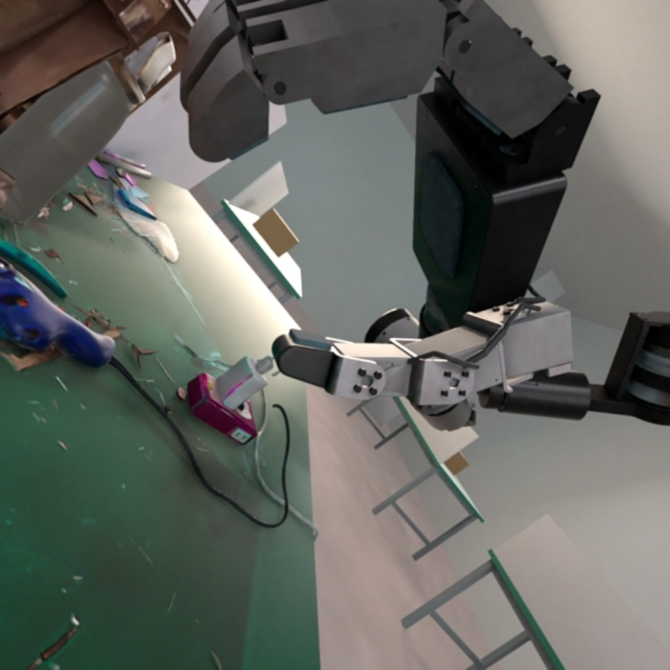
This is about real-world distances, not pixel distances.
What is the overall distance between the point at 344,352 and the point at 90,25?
15.41 inches

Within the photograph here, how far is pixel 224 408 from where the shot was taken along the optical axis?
0.496 meters

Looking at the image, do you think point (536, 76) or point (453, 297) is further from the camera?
point (453, 297)

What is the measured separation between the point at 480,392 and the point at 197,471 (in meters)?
0.483

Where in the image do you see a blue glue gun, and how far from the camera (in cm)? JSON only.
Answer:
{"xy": [29, 323], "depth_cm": 30.1}

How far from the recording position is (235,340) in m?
0.819

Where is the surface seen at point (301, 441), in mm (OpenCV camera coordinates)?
(-62, 198, 764)

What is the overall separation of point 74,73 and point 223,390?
1.107ft

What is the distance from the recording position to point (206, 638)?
0.969 ft

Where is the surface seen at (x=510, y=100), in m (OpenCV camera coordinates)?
(0.062, -0.083, 0.145)

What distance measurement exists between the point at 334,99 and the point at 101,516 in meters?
0.303

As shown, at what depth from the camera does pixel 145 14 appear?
0.346m

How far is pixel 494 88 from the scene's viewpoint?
0.460 feet

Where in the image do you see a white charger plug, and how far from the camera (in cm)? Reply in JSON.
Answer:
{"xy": [252, 379], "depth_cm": 49.3}

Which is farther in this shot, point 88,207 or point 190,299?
point 190,299

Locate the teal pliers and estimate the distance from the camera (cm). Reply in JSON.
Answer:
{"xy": [33, 264], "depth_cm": 38.4}

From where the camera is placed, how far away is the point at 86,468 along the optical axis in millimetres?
303

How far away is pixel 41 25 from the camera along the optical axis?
371 mm

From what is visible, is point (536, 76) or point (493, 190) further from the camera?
point (493, 190)

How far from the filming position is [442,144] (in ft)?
0.697

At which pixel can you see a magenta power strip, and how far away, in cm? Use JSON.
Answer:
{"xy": [224, 419], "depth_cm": 50.1}
